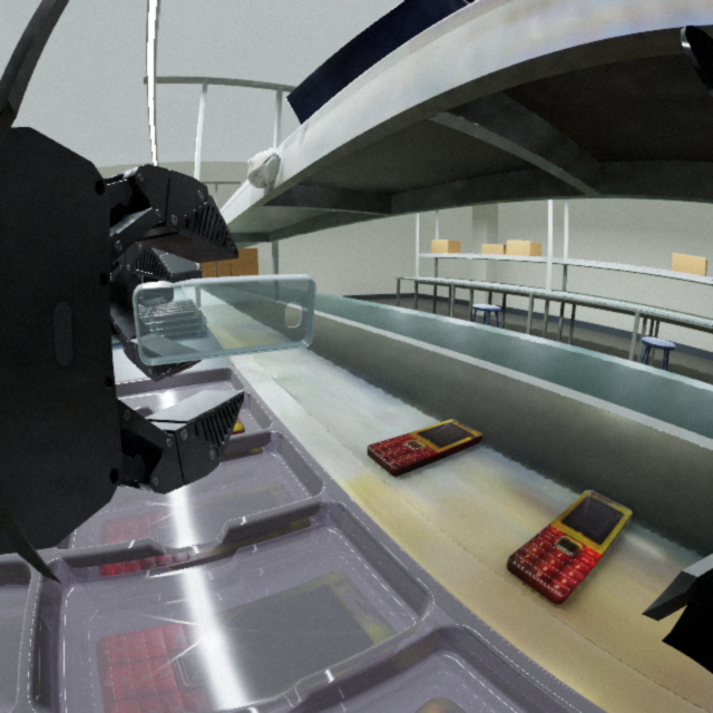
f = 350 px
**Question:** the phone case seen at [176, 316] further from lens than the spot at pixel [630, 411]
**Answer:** no

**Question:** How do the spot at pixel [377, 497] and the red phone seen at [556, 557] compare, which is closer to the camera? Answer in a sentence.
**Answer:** Of the spot at pixel [377, 497] and the red phone seen at [556, 557], the shallower in depth is the red phone seen at [556, 557].

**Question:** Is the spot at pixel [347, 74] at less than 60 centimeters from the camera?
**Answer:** yes

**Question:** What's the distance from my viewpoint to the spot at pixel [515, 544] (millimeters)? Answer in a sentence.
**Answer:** The spot at pixel [515, 544] lies at roughly 228 millimeters from the camera.

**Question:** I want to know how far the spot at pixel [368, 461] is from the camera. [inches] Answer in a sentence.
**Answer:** The distance between the lens and the spot at pixel [368, 461] is 14.2 inches.

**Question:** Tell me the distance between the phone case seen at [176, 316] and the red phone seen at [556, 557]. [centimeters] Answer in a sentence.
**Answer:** The phone case seen at [176, 316] and the red phone seen at [556, 557] are 31.9 centimeters apart.

